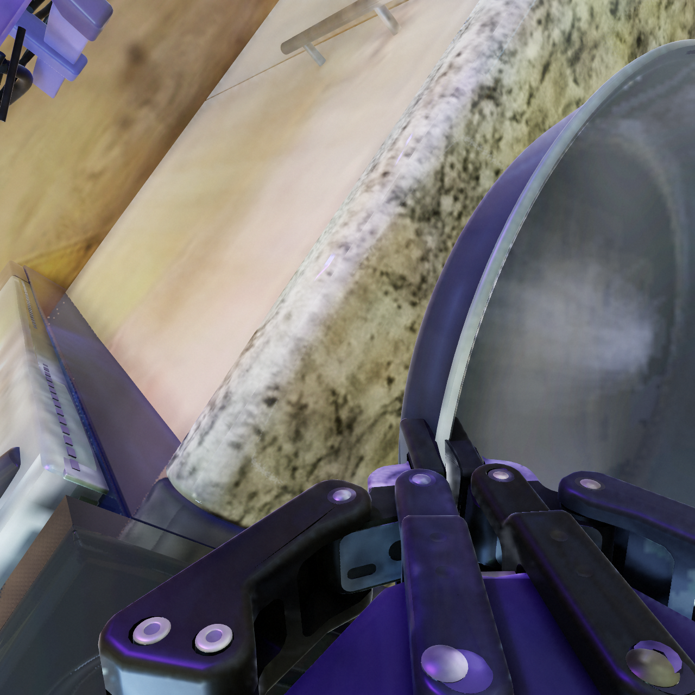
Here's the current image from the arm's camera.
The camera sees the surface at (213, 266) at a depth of 47.1 centimetres.
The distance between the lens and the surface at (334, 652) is 7.9 centimetres.
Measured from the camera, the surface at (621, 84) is 16.1 centimetres away.
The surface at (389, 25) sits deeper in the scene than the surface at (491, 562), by 33.2 centimetres.
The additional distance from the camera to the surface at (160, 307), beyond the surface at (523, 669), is 43.5 centimetres.
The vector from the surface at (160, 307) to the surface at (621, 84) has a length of 43.4 centimetres.
